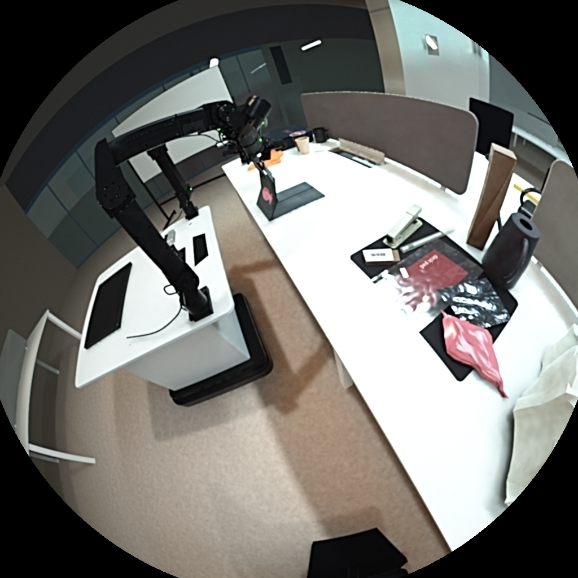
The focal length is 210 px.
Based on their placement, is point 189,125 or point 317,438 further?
point 317,438

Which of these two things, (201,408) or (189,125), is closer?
(189,125)

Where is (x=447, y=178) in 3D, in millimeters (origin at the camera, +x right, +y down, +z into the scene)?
(565, -396, 540)

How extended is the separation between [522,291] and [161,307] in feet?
3.473

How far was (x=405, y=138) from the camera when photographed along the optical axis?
601mm

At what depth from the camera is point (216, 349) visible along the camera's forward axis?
2.878ft

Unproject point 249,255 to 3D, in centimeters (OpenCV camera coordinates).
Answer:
(-34.0, -28.2, 178.6)

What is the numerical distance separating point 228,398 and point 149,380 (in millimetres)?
482

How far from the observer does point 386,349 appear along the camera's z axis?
37.4 centimetres

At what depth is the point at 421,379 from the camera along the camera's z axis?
32.0 cm

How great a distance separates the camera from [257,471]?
0.835 m

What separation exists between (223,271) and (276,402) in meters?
0.812

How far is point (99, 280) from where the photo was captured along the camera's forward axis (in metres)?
0.862

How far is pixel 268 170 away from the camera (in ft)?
1.968

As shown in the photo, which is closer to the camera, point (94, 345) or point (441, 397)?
point (441, 397)

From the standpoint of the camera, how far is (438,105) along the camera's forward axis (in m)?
0.373

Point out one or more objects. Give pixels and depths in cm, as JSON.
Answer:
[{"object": "brown cardboard box", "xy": [487, 220], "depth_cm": 35.0}, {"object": "black container", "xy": [508, 262], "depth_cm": 29.4}, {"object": "pink packet", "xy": [483, 357], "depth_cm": 27.0}, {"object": "shiny dark bag", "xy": [470, 305], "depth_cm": 34.3}]

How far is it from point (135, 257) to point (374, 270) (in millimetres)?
1044
